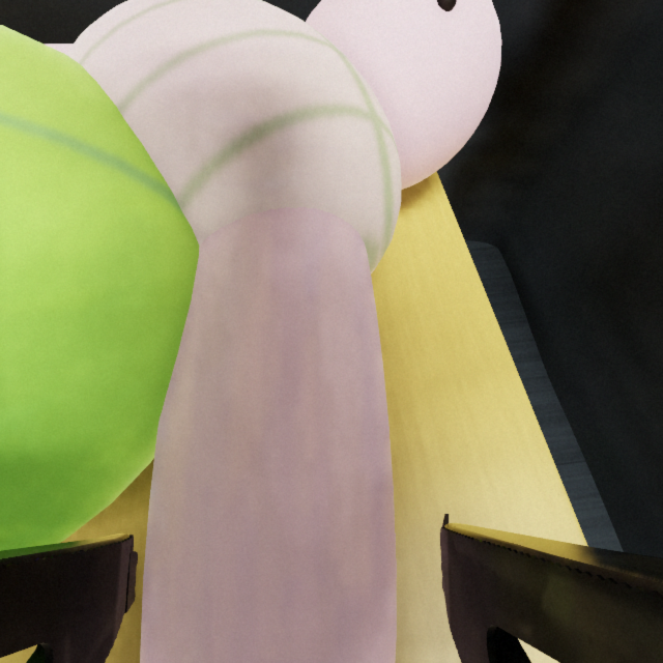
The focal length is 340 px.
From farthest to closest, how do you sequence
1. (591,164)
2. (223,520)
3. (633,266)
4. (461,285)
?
(591,164) → (633,266) → (461,285) → (223,520)

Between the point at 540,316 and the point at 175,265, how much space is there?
104.8 cm

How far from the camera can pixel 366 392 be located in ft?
0.213

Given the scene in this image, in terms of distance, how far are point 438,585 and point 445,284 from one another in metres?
0.107

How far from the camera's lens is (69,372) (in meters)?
0.052

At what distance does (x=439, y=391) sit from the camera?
4.84 inches

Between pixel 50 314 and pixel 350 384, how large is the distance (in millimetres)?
49

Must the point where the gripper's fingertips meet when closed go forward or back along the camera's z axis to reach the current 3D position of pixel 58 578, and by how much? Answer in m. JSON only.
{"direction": "back", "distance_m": 0.019}

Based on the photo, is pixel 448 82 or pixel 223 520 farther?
pixel 448 82

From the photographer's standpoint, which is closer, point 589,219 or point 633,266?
point 633,266

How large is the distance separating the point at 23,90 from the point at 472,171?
0.891 meters

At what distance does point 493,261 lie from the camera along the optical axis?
1120 mm

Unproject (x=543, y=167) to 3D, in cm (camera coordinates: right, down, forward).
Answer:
(46.7, -36.2, 74.6)

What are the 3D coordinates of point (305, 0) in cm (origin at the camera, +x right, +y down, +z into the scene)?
(-2.8, -34.8, 35.5)

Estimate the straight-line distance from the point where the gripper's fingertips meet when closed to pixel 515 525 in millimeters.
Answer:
75

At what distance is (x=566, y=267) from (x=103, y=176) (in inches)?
35.30

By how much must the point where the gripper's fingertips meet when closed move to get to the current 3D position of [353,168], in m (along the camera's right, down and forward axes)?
(0.013, -0.084, 0.018)

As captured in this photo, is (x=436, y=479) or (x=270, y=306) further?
(x=436, y=479)

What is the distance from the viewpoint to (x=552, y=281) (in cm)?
82.2

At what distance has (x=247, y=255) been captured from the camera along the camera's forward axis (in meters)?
0.070

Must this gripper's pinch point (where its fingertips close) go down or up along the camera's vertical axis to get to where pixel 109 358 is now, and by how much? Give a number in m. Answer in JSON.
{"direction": "up", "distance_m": 0.040}

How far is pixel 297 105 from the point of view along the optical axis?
0.078m

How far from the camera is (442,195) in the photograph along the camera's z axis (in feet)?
0.571

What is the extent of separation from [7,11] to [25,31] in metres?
0.015

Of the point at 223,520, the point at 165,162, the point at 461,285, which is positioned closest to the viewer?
the point at 223,520

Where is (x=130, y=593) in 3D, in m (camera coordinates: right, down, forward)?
(-0.038, 0.049, 0.063)

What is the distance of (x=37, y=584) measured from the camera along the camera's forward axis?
0.139 feet
